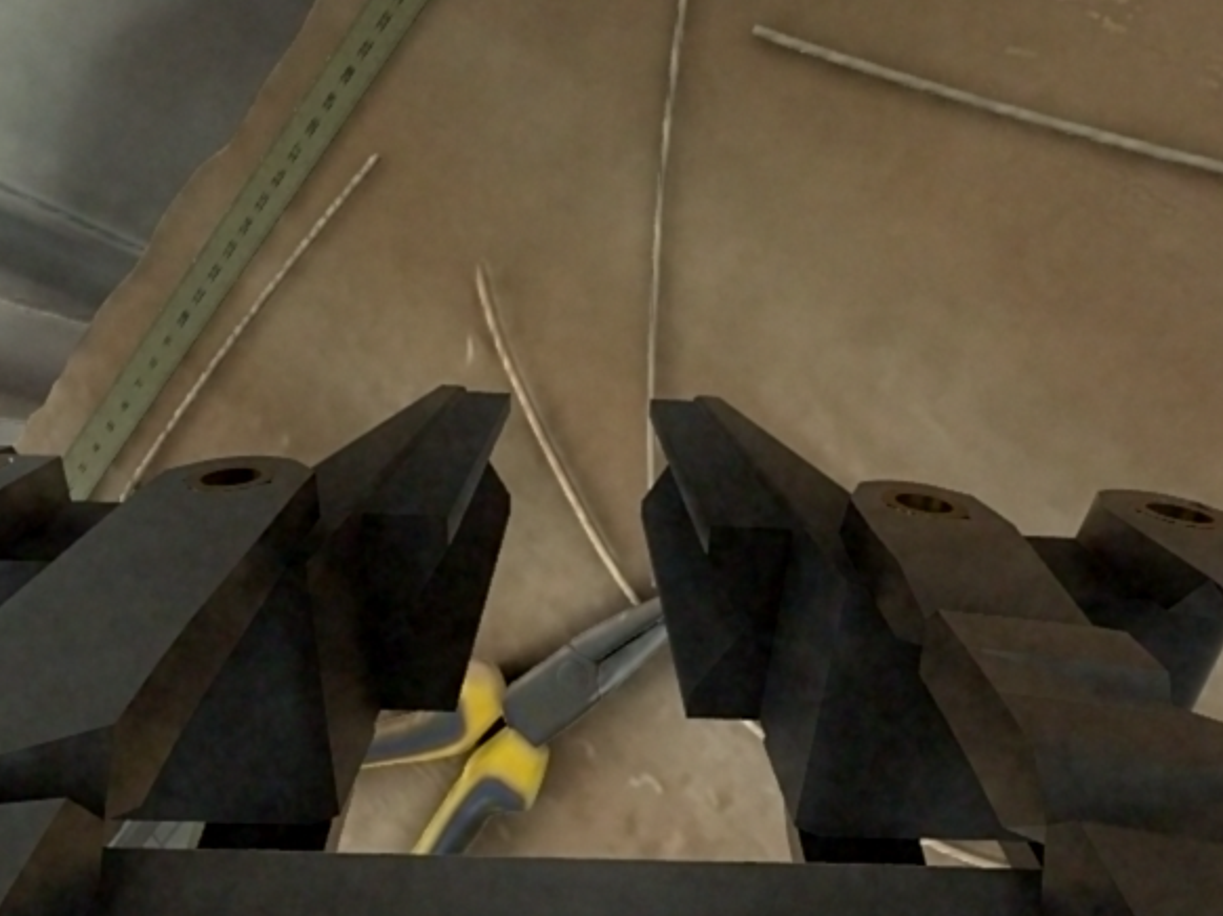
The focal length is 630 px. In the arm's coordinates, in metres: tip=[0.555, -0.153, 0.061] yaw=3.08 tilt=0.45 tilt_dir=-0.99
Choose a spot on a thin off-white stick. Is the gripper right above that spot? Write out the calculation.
Thin off-white stick: at (908, 80)
Going straight down, the gripper lands at: (648, 475)
Gap right in the image ≈ 0.064 m
Gap up in the image ≈ 0.104 m
Image right, in the arm's axes = (cos(yaw), sin(yaw)) = (cos(3.08), sin(3.08)) = (-0.998, 0.062)
Image up, in the arm's axes = (-sin(yaw), cos(yaw)) = (-0.062, -0.998)
Move = gap right * image right + gap up * image up = 0.064 * (-0.998, 0.062) + 0.104 * (-0.062, -0.998) = (-0.070, -0.100) m
New position = tip + move = (0.555, -0.153) + (-0.070, -0.100) = (0.485, -0.253) m
Distance to move = sqrt((-0.070)^2 + (-0.100)^2) = 0.122 m
Lined up (within 0.02 m)? 0.122 >= 0.02, so no
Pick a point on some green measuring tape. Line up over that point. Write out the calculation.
Green measuring tape: at (141, 385)
Going straight down, the gripper lands at: (648, 475)
Gap right in the image ≈ -0.186 m
Gap up in the image ≈ 0.027 m
Image right, in the arm's axes = (cos(yaw), sin(yaw)) = (cos(3.08), sin(3.08)) = (-0.998, 0.062)
Image up, in the arm's axes = (-sin(yaw), cos(yaw)) = (-0.062, -0.998)
Move = gap right * image right + gap up * image up = -0.186 * (-0.998, 0.062) + 0.027 * (-0.062, -0.998) = (0.184, -0.038) m
New position = tip + move = (0.555, -0.153) + (0.184, -0.038) = (0.739, -0.191) m
Distance to move = sqrt(0.184^2 + (-0.038)^2) = 0.188 m
Lined up already (within 0.02 m)? 0.188 >= 0.02, so no
